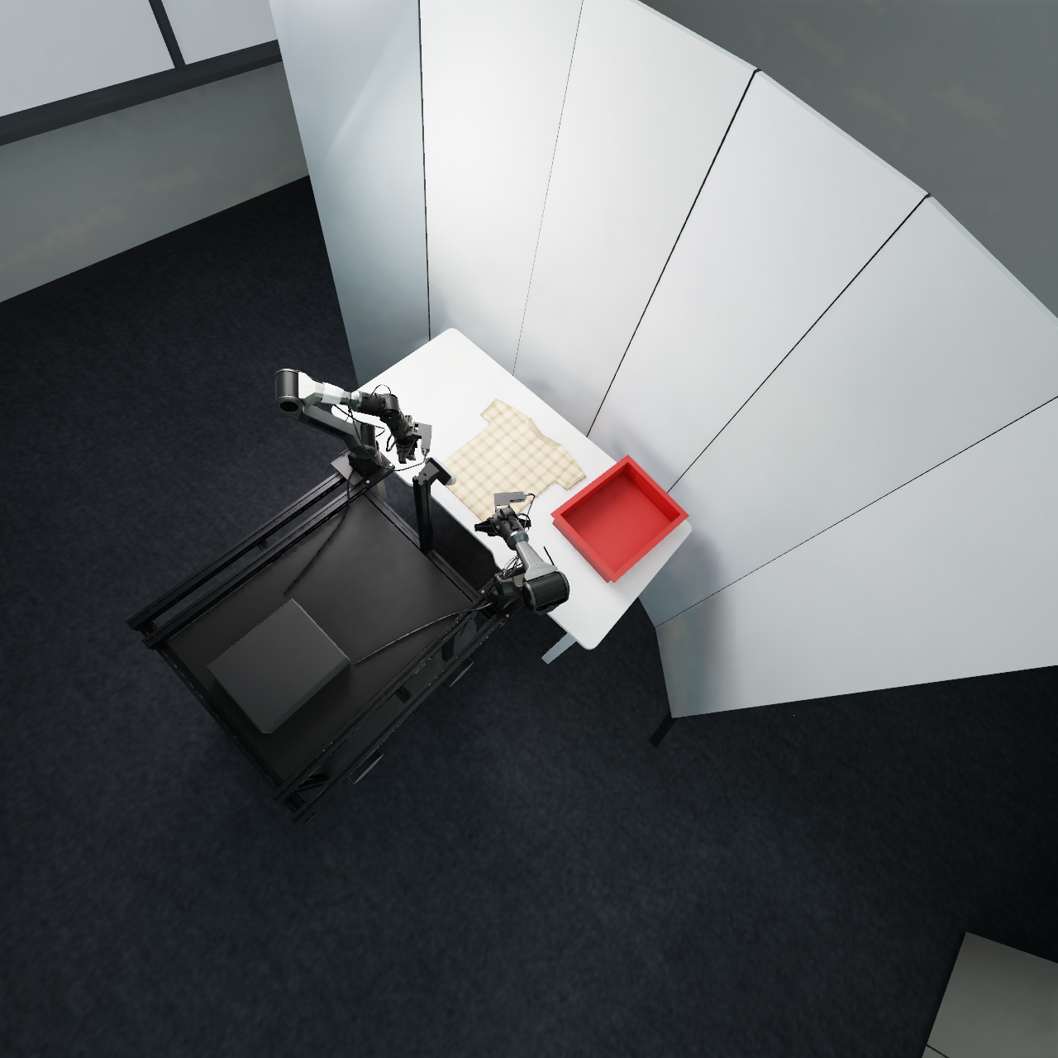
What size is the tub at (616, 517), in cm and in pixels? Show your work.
True size ≈ 29.7 cm
Edges: (589, 484), (649, 551)
Size in pixels = √((649 - 589)² + (551 - 484)²) = 90 px
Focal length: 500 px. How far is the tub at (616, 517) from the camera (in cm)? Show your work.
Depth = focal length × true size / size in pixels = 500 × 29.7 / 90 = 165.0 cm
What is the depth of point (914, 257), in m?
0.937
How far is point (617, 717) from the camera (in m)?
2.203
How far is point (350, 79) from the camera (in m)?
1.363
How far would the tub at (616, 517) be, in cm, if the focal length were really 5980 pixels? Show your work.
Depth = focal length × true size / size in pixels = 5980 × 29.7 / 90 = 1973.4 cm
